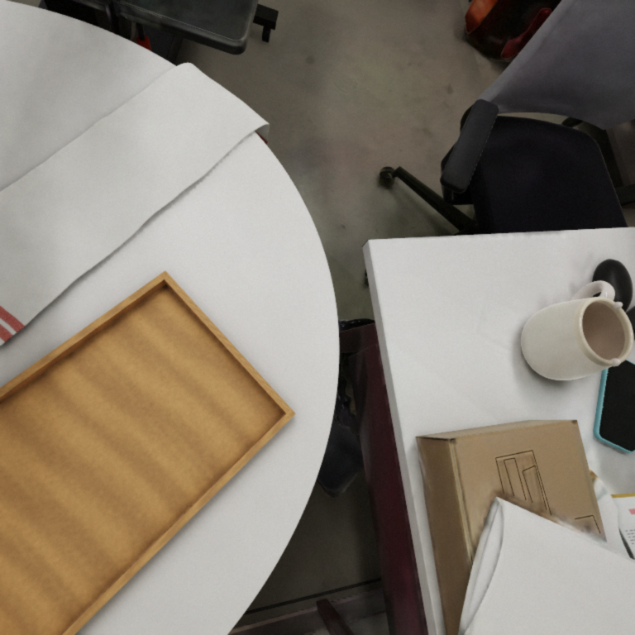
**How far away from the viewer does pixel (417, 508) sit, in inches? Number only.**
19.5

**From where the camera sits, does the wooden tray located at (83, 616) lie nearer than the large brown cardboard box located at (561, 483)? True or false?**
true

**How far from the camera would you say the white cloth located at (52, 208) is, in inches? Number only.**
18.7

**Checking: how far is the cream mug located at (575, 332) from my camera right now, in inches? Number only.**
19.7

